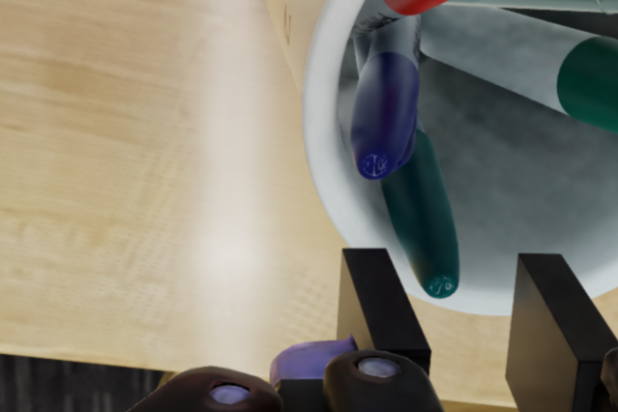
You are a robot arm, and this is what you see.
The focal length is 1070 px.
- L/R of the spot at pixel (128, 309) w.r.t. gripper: left
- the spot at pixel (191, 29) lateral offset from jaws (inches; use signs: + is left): 1.9
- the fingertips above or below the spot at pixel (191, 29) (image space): below
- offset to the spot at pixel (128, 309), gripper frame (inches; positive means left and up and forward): [2.8, -2.9, 6.3]
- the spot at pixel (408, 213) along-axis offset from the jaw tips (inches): 1.1
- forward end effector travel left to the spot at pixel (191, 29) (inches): 6.3
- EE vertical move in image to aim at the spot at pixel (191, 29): up
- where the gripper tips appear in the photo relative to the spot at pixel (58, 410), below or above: above
